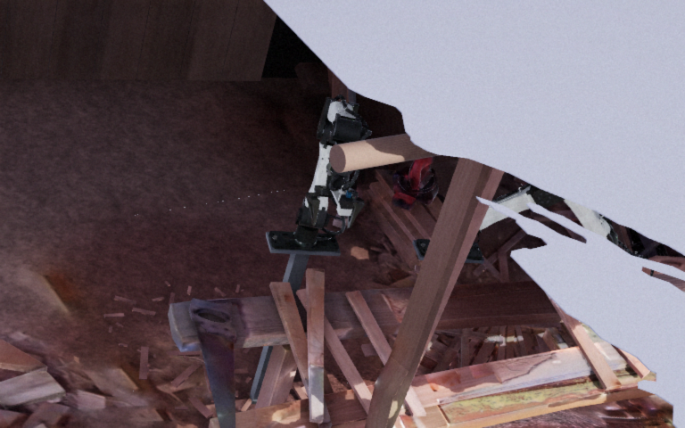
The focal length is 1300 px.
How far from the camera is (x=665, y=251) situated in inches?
211.31

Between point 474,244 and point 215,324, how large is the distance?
897mm

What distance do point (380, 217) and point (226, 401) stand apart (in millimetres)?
1949

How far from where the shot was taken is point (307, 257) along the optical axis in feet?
12.39

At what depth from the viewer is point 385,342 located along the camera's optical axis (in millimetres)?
3570

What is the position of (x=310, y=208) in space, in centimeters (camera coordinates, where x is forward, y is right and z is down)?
(336.6, -8.2, -1.5)

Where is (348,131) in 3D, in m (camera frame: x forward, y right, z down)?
(3.305, 0.015, -0.210)

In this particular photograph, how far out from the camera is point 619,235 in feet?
17.03

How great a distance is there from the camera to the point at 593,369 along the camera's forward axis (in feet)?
12.15

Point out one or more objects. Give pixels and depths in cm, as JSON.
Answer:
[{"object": "hand saw", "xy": [214, 358], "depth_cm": 336.9}, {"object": "wooden slat", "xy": [367, 320], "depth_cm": 362.4}]

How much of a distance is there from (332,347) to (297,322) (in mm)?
123

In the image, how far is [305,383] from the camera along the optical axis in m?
3.38

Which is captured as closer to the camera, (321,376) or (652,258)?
(321,376)

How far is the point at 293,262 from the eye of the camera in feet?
12.40

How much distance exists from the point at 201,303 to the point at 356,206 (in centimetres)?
51.5

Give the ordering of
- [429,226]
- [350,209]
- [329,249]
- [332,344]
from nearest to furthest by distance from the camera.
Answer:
1. [350,209]
2. [332,344]
3. [329,249]
4. [429,226]

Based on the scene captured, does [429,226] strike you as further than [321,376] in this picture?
Yes

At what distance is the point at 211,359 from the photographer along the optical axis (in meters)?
3.36
